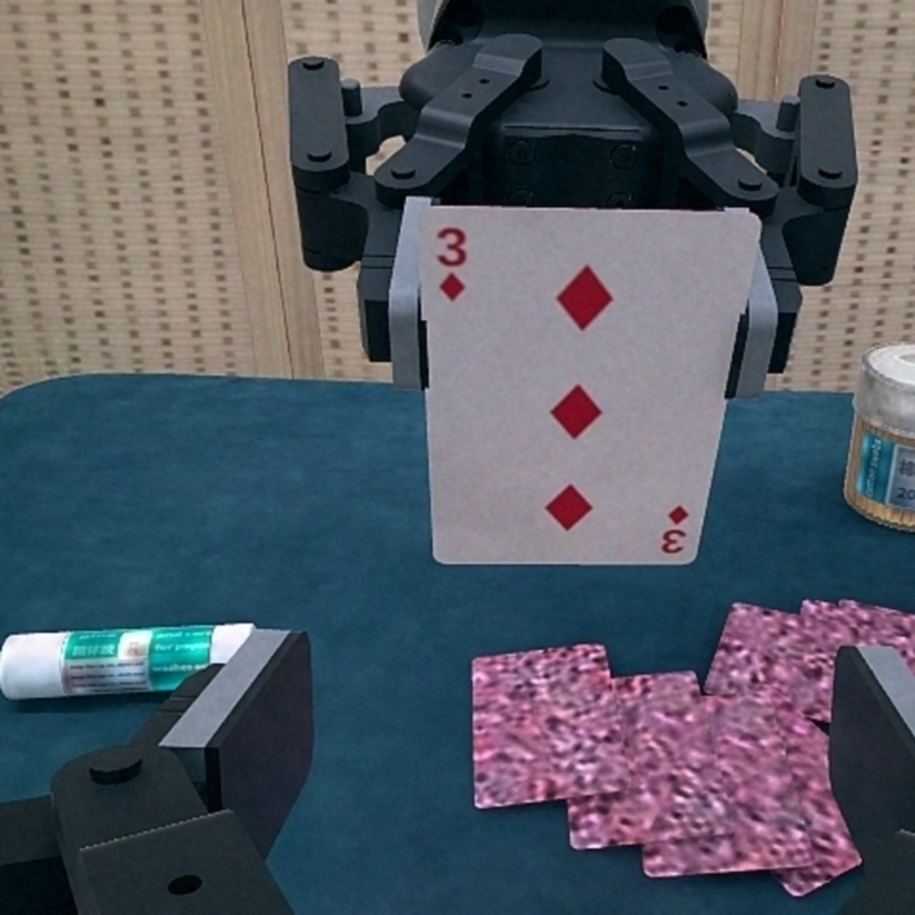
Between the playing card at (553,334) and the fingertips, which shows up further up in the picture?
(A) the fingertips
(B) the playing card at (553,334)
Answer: (B) the playing card at (553,334)
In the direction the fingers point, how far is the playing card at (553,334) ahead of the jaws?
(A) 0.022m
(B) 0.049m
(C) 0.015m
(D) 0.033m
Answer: (B) 0.049m
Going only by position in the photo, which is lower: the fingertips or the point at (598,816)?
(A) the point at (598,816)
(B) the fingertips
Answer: (A) the point at (598,816)
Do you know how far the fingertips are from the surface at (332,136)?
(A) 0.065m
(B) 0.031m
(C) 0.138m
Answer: (C) 0.138m
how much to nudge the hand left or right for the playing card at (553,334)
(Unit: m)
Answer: 0.004m to the left.
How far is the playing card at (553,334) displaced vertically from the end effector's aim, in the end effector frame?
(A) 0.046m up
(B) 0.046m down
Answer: (A) 0.046m up
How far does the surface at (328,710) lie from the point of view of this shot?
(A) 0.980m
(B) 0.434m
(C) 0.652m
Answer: (B) 0.434m
